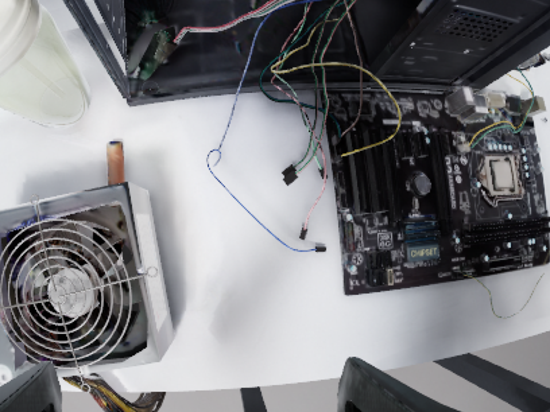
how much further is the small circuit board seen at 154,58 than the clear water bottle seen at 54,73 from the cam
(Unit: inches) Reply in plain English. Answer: The additional distance from the camera to the small circuit board seen at 154,58, beyond the clear water bottle seen at 54,73, is 4.5 inches.
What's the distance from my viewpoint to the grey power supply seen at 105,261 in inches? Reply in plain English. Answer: The grey power supply seen at 105,261 has a depth from the camera of 10.6 inches.
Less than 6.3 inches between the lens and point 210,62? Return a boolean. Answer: False
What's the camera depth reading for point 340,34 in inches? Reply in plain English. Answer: From the look of it, point 340,34 is 15.4 inches from the camera.
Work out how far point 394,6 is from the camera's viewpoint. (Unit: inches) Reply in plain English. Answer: The scene depth at point 394,6 is 16.1 inches.
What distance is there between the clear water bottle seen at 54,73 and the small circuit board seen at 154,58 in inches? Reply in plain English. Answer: The distance separating the clear water bottle seen at 54,73 and the small circuit board seen at 154,58 is roughly 5.2 inches.
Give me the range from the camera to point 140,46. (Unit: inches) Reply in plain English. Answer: The estimated depth of point 140,46 from the camera is 13.9 inches.
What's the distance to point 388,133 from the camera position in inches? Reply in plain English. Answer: Relative to the camera, point 388,133 sits at a depth of 14.6 inches.
